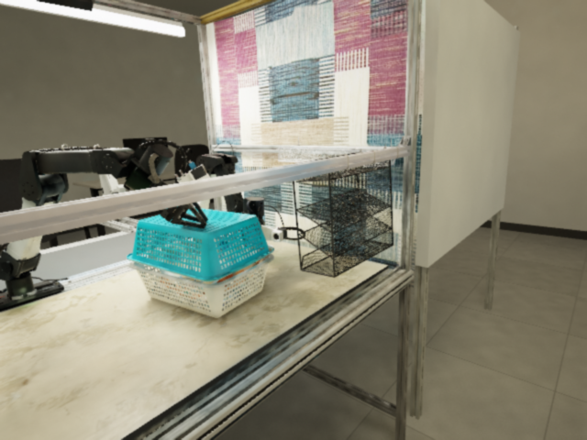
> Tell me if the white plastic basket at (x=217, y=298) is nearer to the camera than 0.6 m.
no
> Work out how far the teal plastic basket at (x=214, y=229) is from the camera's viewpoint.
0.878 m
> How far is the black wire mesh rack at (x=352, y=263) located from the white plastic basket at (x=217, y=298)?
0.367 m
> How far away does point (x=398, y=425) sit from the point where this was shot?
1.389 m
